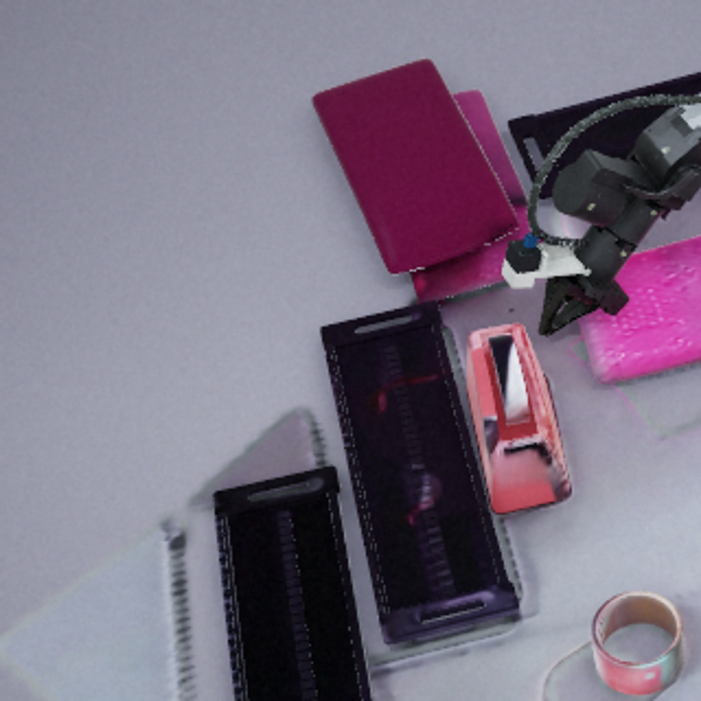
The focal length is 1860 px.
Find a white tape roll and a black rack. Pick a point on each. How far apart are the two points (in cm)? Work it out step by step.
White tape roll: at (504, 371), depth ≈ 197.8 cm
Black rack: at (447, 535), depth ≈ 196.0 cm
Difference across the image ≈ 18.3 cm
Depth difference = 197.8 - 196.0 = 1.8 cm
Straight-line distance = sqrt(difference across the image^2 + depth difference^2) = sqrt(18.3^2 + 1.8^2) = 18.4 cm
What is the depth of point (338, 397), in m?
2.088
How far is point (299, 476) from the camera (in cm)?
202.5
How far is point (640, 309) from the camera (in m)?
2.132
